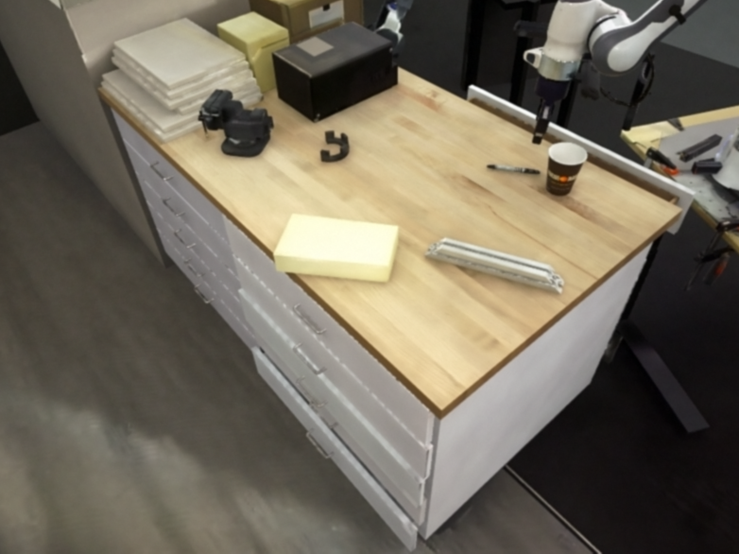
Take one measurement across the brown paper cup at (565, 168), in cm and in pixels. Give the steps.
Real span ≈ 12.8 cm
Opposite edges: (564, 195), (568, 142)
Span in the image = √((568 − 564)² + (195 − 142)²) = 53 px
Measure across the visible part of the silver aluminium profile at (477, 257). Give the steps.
Real span ≈ 29.6 cm
Opposite edges: (430, 244), (564, 281)
Span in the image = √((564 − 430)² + (281 − 244)²) = 139 px
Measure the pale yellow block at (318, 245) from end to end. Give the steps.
Real span ≈ 26.1 cm
Opposite edges: (278, 241), (394, 255)
Span in the image = √((394 − 278)² + (255 − 241)²) = 117 px
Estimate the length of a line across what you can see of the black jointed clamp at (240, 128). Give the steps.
Real span ≈ 20.4 cm
Opposite edges: (200, 108), (267, 142)
Span in the image = √((267 − 200)² + (142 − 108)²) = 75 px
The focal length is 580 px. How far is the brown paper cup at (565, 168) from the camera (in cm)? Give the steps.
Distance from the camera = focal length × real span / span in the image = 580 × 12.8 / 53 = 140.1 cm
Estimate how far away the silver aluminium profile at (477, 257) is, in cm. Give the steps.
Distance from the camera = focal length × real span / span in the image = 580 × 29.6 / 139 = 123.5 cm
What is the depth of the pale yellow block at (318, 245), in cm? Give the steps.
Distance from the camera = focal length × real span / span in the image = 580 × 26.1 / 117 = 129.4 cm
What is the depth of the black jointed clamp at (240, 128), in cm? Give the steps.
Distance from the camera = focal length × real span / span in the image = 580 × 20.4 / 75 = 157.8 cm
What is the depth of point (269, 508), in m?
1.806
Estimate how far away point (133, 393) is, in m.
2.124
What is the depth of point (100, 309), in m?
2.421
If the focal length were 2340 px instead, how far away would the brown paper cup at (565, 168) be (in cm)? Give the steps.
Distance from the camera = focal length × real span / span in the image = 2340 × 12.8 / 53 = 565.1 cm
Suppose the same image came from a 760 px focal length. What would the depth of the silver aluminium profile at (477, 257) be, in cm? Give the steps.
Distance from the camera = focal length × real span / span in the image = 760 × 29.6 / 139 = 161.8 cm
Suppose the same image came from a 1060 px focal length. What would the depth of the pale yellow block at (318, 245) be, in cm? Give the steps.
Distance from the camera = focal length × real span / span in the image = 1060 × 26.1 / 117 = 236.5 cm
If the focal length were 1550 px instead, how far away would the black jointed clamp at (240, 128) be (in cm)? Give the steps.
Distance from the camera = focal length × real span / span in the image = 1550 × 20.4 / 75 = 421.6 cm
